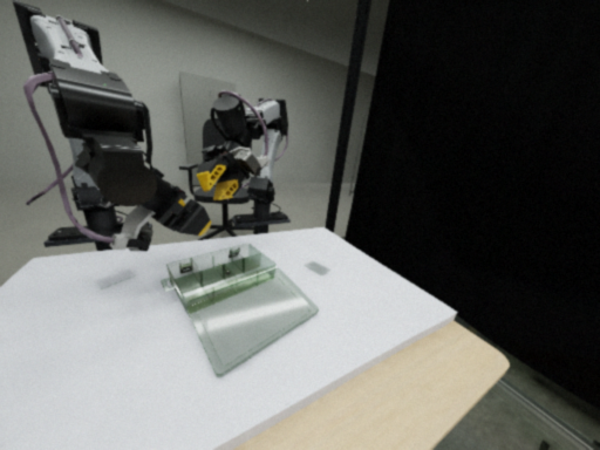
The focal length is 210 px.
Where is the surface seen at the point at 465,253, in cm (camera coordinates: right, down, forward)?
(91.2, 15.8, 114.3)

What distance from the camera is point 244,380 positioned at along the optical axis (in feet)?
0.898

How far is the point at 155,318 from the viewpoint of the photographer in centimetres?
35.2

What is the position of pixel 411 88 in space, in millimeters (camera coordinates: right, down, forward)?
(720, -878, 1338)

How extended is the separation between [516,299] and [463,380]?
3.251 feet

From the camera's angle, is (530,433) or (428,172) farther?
(428,172)

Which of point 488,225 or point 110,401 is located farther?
point 488,225

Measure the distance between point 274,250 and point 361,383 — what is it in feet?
1.267

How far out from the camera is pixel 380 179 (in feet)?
5.255

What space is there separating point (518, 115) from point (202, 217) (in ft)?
4.512

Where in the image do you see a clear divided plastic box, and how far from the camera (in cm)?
[230,332], 32.6 cm

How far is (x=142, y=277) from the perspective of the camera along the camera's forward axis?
1.467 feet

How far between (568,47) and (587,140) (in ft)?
1.195

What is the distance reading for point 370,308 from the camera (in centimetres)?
42.2

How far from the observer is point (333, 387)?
11.39 inches

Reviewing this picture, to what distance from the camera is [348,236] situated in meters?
1.928

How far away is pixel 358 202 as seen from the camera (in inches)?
70.39
